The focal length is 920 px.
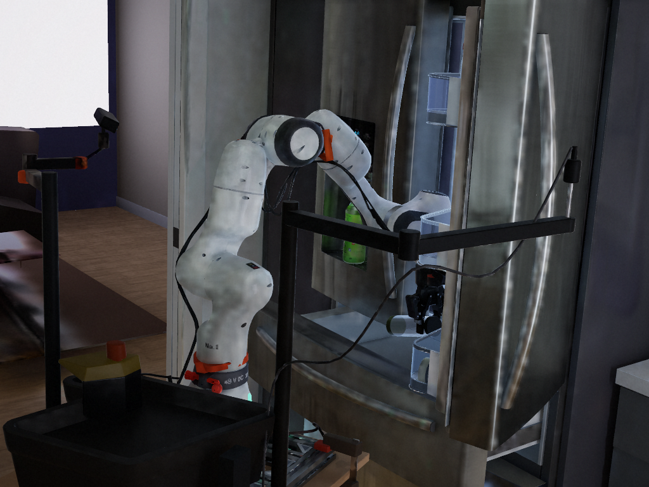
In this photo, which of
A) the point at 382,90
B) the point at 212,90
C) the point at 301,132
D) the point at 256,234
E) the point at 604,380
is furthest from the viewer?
the point at 256,234

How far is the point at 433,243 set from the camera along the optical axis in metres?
1.45

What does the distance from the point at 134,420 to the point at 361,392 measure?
0.67m

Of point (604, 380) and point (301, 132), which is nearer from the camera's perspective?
point (301, 132)

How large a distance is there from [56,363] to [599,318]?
4.119ft

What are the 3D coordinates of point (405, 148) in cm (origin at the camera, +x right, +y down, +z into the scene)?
(21.0, -24.8, 238.8)

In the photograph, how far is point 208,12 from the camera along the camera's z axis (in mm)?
2886

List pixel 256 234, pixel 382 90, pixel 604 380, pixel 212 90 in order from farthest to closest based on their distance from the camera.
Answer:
pixel 256 234, pixel 212 90, pixel 382 90, pixel 604 380

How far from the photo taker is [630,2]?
200.1cm

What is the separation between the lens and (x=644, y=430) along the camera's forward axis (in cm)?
222.0

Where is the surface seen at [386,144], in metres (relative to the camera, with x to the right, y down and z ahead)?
(0.158, -0.254, 2.351)

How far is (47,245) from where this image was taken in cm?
187.4

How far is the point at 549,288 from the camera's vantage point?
1926 mm

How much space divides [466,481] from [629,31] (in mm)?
1065

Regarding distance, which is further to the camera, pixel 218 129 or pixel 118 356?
pixel 218 129

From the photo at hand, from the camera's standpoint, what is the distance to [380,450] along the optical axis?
88.56 inches

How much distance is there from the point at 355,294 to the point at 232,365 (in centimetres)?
72.3

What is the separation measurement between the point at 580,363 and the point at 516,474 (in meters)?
0.34

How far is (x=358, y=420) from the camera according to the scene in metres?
2.30

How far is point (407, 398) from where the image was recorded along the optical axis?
7.065ft

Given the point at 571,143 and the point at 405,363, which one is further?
the point at 405,363

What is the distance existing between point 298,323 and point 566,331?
774 mm

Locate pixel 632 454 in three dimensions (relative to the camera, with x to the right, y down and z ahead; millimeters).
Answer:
(759, 520, 2257)
